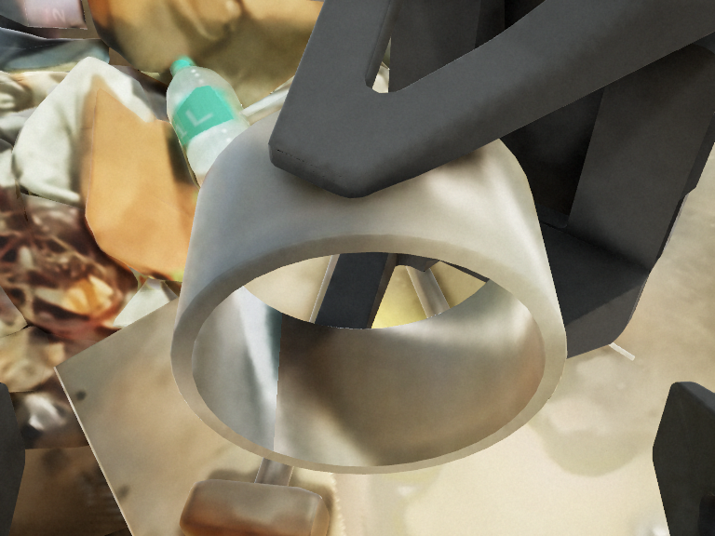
Along the optical axis, pixel 224,48 lies beyond the grey ring @ 241,383 by 81 centimeters.
Relative to the camera, the off-white rag @ 65,162 sits at a depth of 86 centimeters.
The estimated depth of the orange cloth @ 154,202 from the camera is 85 centimeters.
The Euclidean distance from the orange cloth @ 154,202 to the off-white rag @ 65,162 measures 11 centimeters.
Measured from the camera, pixel 182,209 is 86 centimeters away.
The camera is separated from pixel 255,386 by 14 centimeters.
